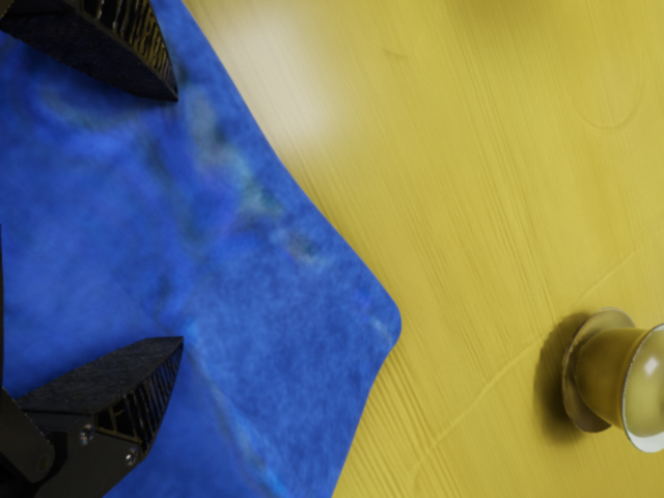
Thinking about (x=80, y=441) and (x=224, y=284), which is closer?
(x=80, y=441)

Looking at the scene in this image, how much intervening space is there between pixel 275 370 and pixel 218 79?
0.437 feet

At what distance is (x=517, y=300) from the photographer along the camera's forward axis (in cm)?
32.4

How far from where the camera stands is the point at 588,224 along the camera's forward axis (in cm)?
35.6

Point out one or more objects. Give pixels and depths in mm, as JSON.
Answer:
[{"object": "teacup bowl", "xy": [604, 370], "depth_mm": 309}]

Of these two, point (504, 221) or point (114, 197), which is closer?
point (114, 197)

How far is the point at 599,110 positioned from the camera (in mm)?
352

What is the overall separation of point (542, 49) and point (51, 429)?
0.359 metres

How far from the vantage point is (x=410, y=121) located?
0.272m

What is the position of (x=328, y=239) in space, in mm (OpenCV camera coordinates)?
(-2, -5, 227)

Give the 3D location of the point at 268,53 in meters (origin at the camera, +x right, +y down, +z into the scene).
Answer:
(-0.033, -0.102, 0.229)

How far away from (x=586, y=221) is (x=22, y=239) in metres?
0.373

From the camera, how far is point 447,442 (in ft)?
0.995

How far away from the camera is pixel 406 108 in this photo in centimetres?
27.0

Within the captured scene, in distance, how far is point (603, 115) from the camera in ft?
1.163

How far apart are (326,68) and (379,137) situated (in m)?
0.049

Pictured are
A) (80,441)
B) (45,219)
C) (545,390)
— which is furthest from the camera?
(545,390)

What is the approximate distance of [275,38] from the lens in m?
0.230
